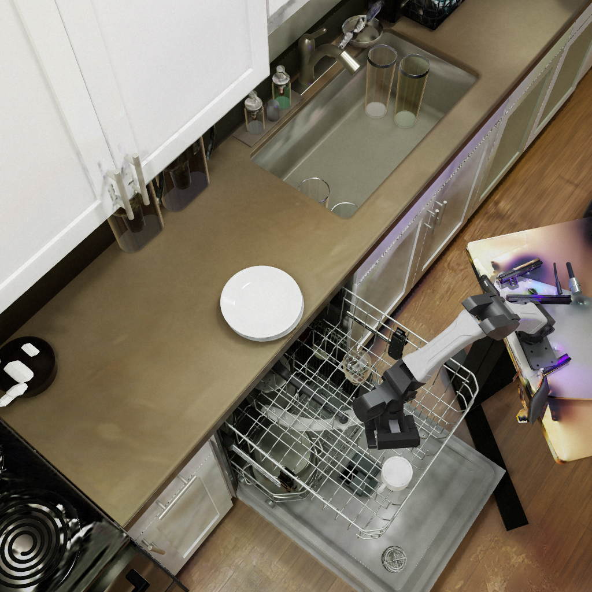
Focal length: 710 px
How far is the dishwasher rack at (395, 344) from me, looking through this camera?
1. 2.00 meters
2. 3.88 meters
1

Which has more distance from the camera: the glass at (378, 87) or the white mug at (392, 472)?
1. the glass
2. the white mug
1

For the white plate at (252, 289) and point (408, 276), which is farther from the camera?
1. point (408, 276)
2. the white plate at (252, 289)
1

So how far away from us is the black container at (30, 378) in this picture?
1. 3.60 meters
2. 1.67 meters
2

